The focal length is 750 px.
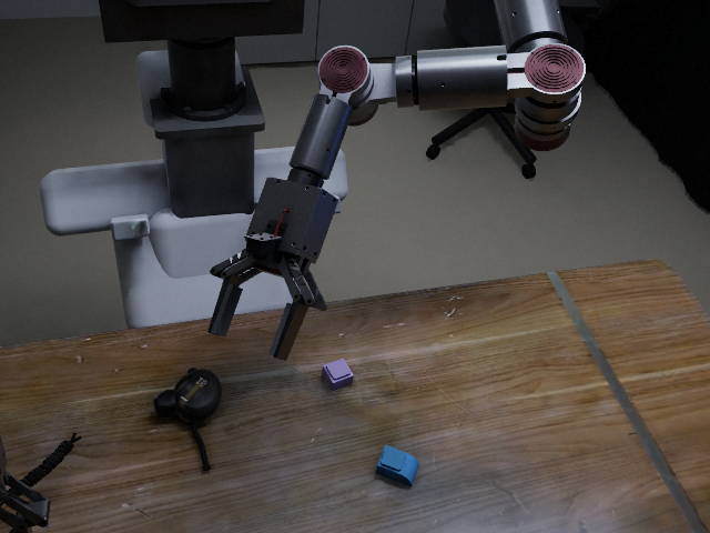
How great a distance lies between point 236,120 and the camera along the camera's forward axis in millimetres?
1162

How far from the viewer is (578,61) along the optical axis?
0.891 m

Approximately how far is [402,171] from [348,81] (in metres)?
1.901

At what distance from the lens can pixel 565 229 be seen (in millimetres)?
2632

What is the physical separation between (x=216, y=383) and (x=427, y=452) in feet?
0.932

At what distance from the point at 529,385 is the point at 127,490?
21.58 inches

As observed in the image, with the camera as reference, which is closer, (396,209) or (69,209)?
(69,209)

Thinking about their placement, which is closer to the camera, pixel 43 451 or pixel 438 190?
pixel 43 451

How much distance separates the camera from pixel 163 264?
51.10 inches

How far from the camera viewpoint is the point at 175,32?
1.022 m

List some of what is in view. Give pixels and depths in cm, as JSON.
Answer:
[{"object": "black tape measure", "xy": [206, 390], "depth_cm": 94.9}, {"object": "black braided strap", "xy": [51, 461], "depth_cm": 83.0}]

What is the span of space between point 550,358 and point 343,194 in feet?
1.608

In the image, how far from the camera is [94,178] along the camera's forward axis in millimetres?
1230

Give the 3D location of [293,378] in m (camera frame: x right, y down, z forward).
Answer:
(-0.084, 0.152, 1.016)

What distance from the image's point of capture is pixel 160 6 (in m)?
0.990

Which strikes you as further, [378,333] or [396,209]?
[396,209]

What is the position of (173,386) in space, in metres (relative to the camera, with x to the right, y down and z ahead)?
(-0.240, 0.159, 0.988)

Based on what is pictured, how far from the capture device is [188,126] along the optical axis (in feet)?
3.737
